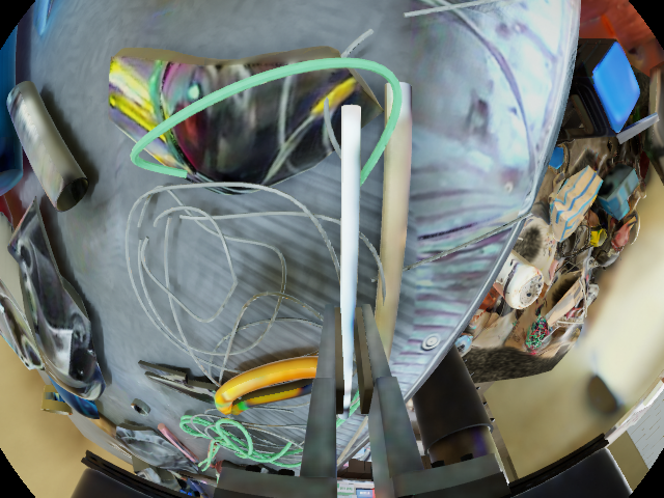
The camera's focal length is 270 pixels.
**How far does the camera sit from the orange handled pliers at pixel (x=264, y=393), in cm? Format: JSON**
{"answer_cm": 20.3}

**Tell me the distance from the camera to the spot at pixel (x=133, y=221). (in cm) Format: JSON**
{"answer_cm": 15.9}

**In the actual world, the orange handled pliers at pixel (x=264, y=393) are how far from the mottled grey cylinder at pixel (x=65, y=171), in cm? Format: JSON**
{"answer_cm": 23.6}

**Which is further into the scene, the mottled grey cylinder at pixel (x=65, y=171) or the spot at pixel (x=251, y=481)? Format: JSON**
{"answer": "mottled grey cylinder at pixel (x=65, y=171)"}

